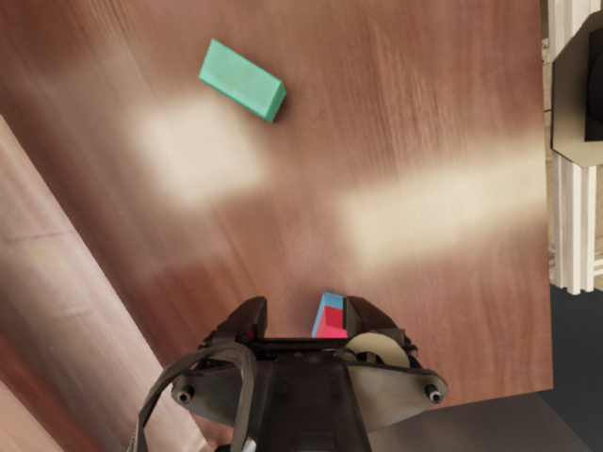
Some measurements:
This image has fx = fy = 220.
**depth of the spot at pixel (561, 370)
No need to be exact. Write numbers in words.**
forty-six centimetres

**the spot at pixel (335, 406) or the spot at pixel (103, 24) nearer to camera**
the spot at pixel (335, 406)

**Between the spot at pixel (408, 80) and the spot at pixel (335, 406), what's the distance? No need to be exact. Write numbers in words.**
twenty-three centimetres

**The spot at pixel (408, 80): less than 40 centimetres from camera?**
yes

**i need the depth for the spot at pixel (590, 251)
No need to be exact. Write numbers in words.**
twenty-three centimetres

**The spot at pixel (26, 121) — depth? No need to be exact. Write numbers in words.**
twenty-two centimetres

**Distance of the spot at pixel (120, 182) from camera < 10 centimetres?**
no

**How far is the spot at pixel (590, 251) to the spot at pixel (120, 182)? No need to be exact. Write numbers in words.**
forty-nine centimetres

